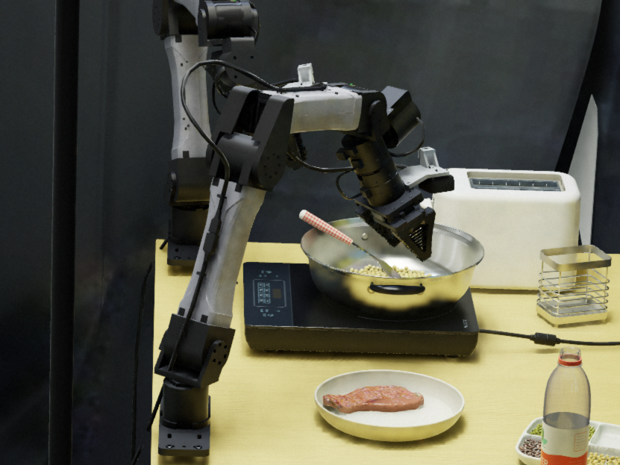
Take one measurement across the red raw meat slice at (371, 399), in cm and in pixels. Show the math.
Physical size ≈ 14.8 cm
Edges: (323, 401), (423, 397)
Size in the image = √((423 − 323)² + (401 − 397)²) = 100 px
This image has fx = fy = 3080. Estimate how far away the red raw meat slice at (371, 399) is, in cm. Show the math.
Depth = focal length × physical size ÷ size in the image = 3080 × 14.8 ÷ 100 = 455.8 cm
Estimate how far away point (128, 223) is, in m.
5.349
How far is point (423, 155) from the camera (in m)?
4.478
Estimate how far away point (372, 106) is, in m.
4.334
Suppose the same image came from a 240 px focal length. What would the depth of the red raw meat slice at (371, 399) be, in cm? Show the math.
Depth = focal length × physical size ÷ size in the image = 240 × 14.8 ÷ 100 = 35.5 cm
